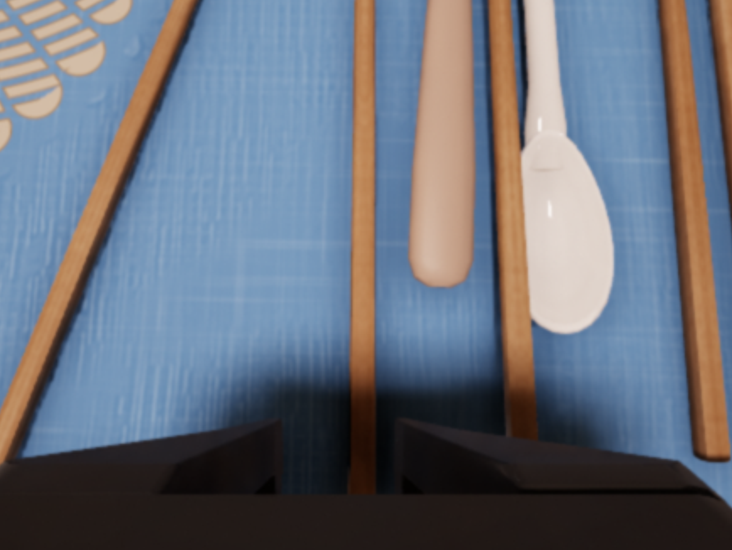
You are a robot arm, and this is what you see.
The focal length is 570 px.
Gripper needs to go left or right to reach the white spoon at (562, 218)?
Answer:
right
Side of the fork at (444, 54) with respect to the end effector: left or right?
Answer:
right
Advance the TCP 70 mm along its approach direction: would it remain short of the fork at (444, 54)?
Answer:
no
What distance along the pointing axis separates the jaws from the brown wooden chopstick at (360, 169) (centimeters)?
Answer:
2.9
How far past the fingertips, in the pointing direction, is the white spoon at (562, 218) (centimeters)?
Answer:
2.7
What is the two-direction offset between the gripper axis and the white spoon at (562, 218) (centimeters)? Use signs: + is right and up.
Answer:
[5.8, 4.9]
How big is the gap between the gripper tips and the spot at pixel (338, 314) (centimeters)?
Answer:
3.4
